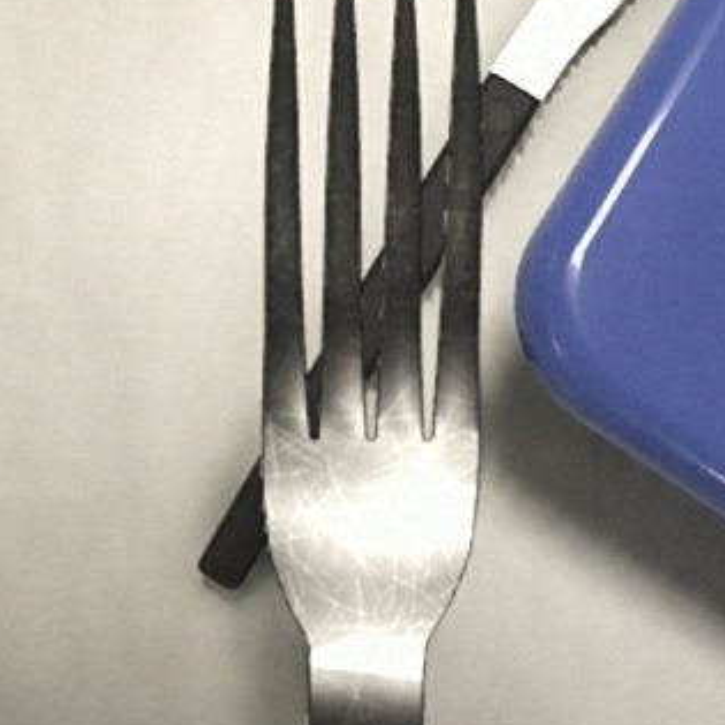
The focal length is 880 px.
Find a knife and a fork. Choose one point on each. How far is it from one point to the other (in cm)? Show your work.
Knife: at (569, 19), depth ≈ 17.0 cm
Fork: at (392, 558), depth ≈ 8.1 cm
Gap across the image ≈ 9.6 cm
Depth gap = 17.0 - 8.1 = 8.9 cm
Straight-line distance = sqrt(gap across the image^2 + depth gap^2) = sqrt(9.6^2 + 8.9^2) = 13.1 cm
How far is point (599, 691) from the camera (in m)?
0.164
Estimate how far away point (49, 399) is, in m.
0.167
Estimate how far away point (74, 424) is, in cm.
16.6
